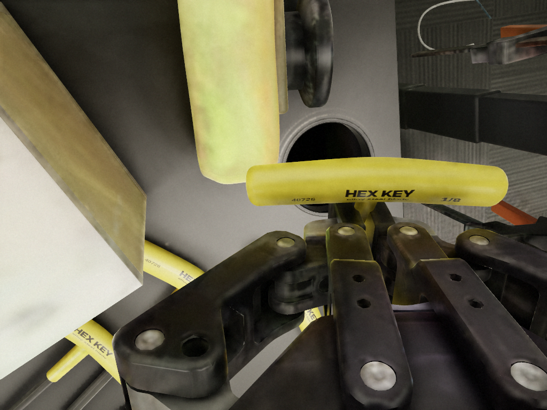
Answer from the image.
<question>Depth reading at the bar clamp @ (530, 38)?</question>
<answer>Approx. 14.9 in</answer>
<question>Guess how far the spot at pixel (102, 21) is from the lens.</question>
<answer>Approx. 10.5 in</answer>
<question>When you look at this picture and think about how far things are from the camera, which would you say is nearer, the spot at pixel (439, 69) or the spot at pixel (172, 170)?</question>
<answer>The spot at pixel (172, 170)</answer>
